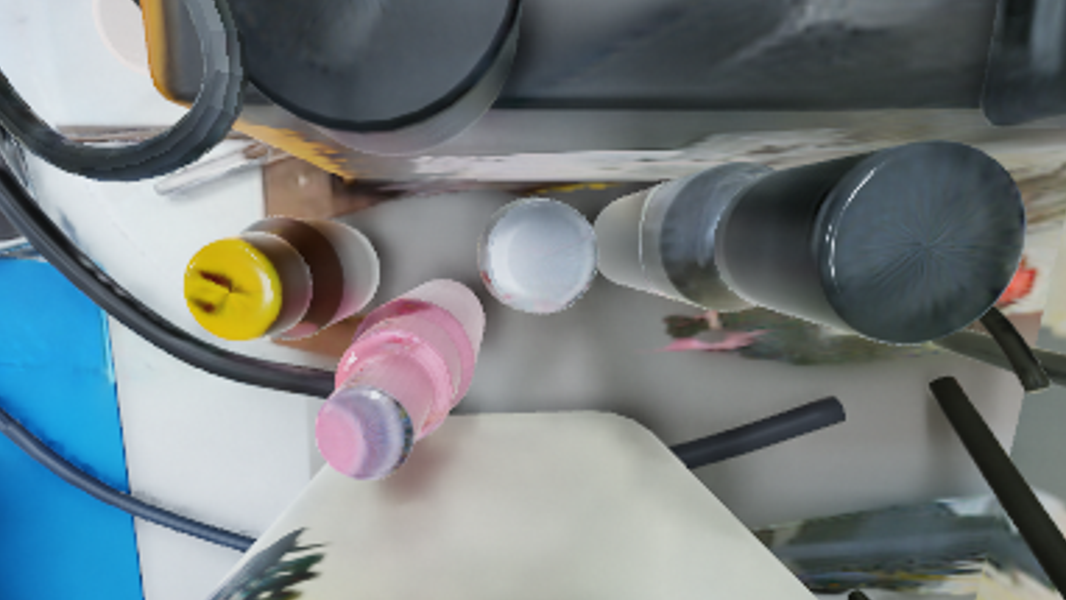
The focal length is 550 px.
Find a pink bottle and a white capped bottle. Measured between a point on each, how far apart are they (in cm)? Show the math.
Pink bottle: pixel (447, 322), depth ≈ 14.0 cm
White capped bottle: pixel (551, 241), depth ≈ 13.5 cm
Gap in the image plane ≈ 3.2 cm
Depth gap = 14.0 - 13.5 = 0.5 cm
Total distance = sqrt(gap in the image plane^2 + depth gap^2) = sqrt(3.2^2 + 0.5^2) = 3.2 cm
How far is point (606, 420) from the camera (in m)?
0.215
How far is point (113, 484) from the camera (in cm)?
23.8
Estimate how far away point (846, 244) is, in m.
0.070
